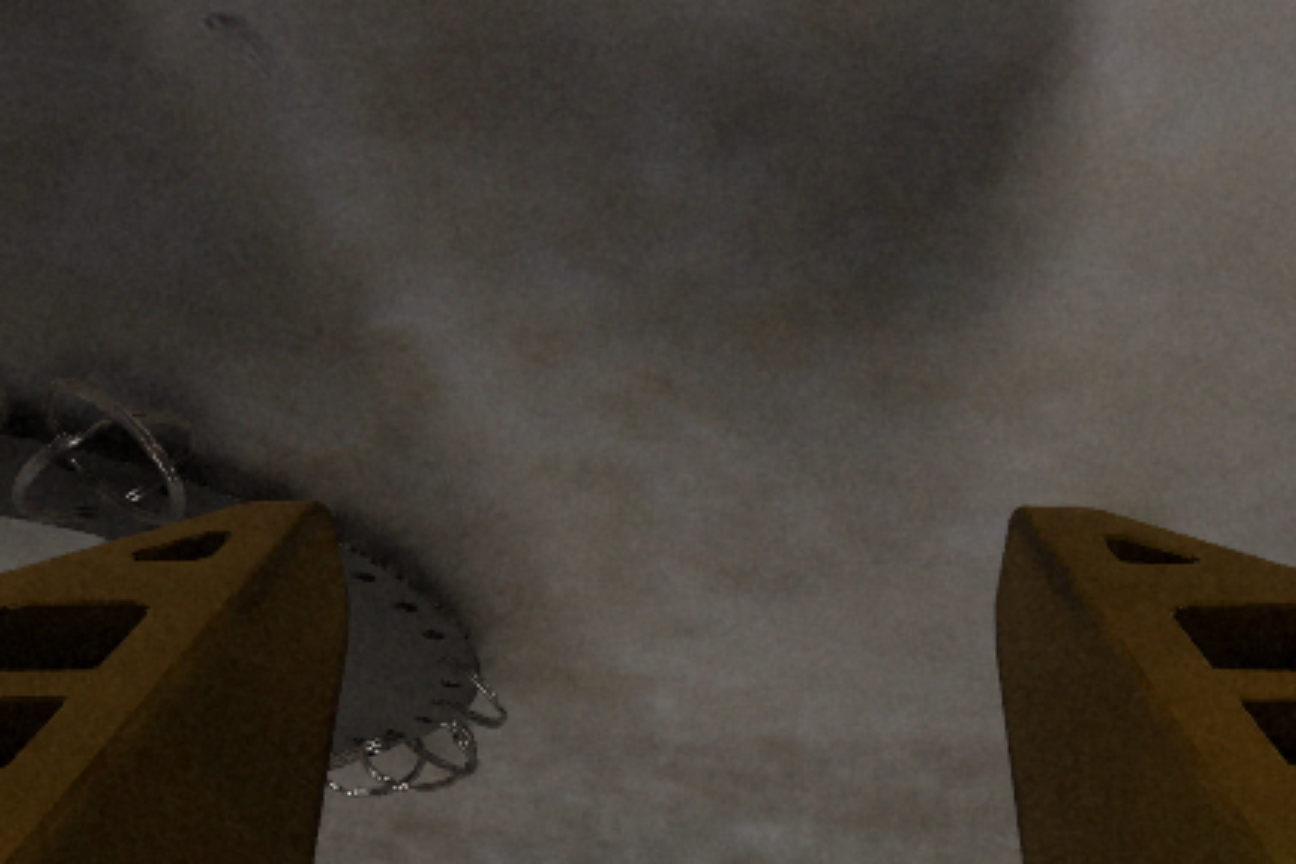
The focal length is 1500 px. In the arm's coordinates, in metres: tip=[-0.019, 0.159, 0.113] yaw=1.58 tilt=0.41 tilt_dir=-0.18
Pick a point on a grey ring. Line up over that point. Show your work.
Grey ring: at (1, 454)
Going straight down, the gripper lands at: (717, 134)
Gap right in the image ≈ -0.094 m
Gap up in the image ≈ -0.066 m
Image right, in the arm's axes = (cos(yaw), sin(yaw)) = (cos(1.58), sin(1.58)) = (-0.009, 1.000)
Image up, in the arm's axes = (-sin(yaw), cos(yaw)) = (-1.000, -0.009)
Move = gap right × image right + gap up × image up = -0.094 × (-0.009, 1.000) + (-0.066) × (-1.000, -0.009) = (0.067, -0.093) m
Goal = tip + move = (-0.019, 0.159) + (0.067, -0.093) = (0.048, 0.066) m
Length of the move = √(0.067² + (-0.093)²) = 0.115 m
Lined up already (within 0.02 m)? 0.115 ≥ 0.02, so no
